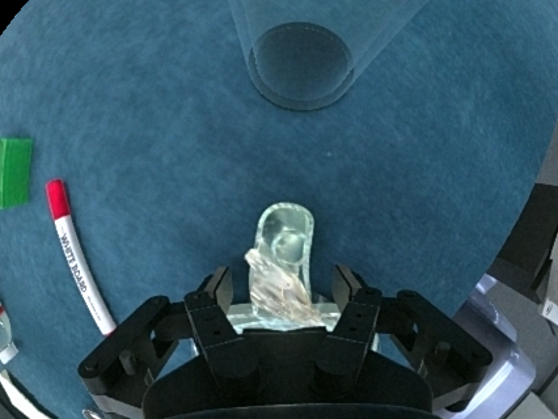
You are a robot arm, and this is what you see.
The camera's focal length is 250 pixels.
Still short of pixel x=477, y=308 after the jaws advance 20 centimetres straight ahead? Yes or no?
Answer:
no
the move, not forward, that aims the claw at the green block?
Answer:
left: 25 centimetres, up: 8 centimetres
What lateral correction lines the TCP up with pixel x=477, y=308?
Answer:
right: 36 centimetres
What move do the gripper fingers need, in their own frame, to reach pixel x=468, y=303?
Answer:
right: 34 centimetres, down: 14 centimetres, forward: 17 centimetres
